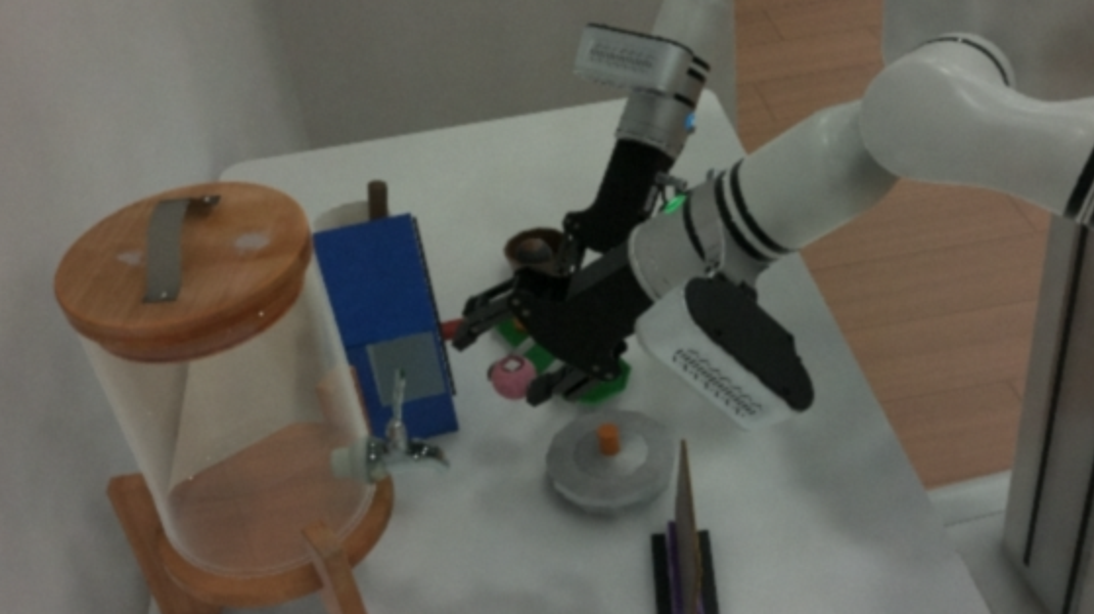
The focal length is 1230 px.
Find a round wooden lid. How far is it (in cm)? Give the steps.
Position in the image: (227, 263)
Opposite edges: (60, 306), (309, 224)
Span in the image = sqrt((309 - 60)^2 + (306 - 224)^2) = 262 px
Actual span ≈ 14.8 cm
Depth = focal length * actual span / span in the image = 1230 * 14.8 / 262 = 69.5 cm
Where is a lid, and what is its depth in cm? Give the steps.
Position in the image: (611, 456)
Opposite edges: (546, 458), (674, 458)
Span in the image = 674 - 546 = 128 px
Actual span ≈ 10.3 cm
Depth = focal length * actual span / span in the image = 1230 * 10.3 / 128 = 99.0 cm
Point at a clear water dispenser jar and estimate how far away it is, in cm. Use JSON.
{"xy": [233, 474], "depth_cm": 74.6}
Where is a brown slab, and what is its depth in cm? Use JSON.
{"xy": [685, 550], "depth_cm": 85.7}
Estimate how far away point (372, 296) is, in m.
1.025
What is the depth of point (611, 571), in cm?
91.3
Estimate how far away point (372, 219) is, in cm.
116.8
